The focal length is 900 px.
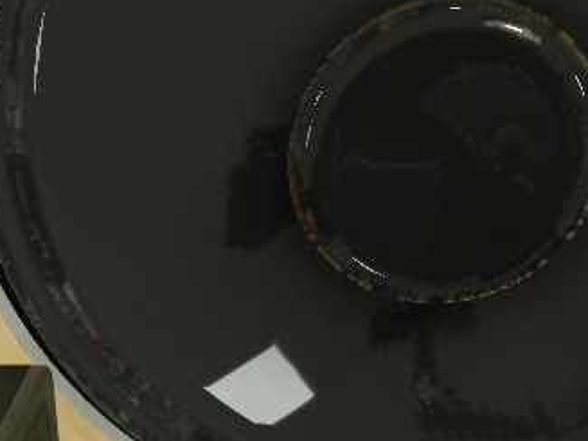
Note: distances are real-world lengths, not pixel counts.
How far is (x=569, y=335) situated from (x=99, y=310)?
5.9 centimetres

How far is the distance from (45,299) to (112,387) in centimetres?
1.5

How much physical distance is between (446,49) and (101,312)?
59 millimetres

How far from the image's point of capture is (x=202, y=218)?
0.108 metres

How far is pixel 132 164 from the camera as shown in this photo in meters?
0.108

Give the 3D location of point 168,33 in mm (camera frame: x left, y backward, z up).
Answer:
(14, -103, 21)

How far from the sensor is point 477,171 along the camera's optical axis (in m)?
0.083

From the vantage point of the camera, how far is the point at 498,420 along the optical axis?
0.116 metres

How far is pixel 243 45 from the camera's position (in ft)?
0.332

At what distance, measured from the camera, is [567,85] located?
0.266ft

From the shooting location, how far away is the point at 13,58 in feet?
0.361

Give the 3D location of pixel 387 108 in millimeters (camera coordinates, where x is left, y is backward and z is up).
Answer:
(-9, -82, 10)

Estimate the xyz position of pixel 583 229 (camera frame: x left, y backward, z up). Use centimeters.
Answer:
(-3.4, -10.5, -0.1)

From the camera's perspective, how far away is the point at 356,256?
8.6 centimetres

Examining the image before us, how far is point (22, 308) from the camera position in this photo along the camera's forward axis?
128 mm
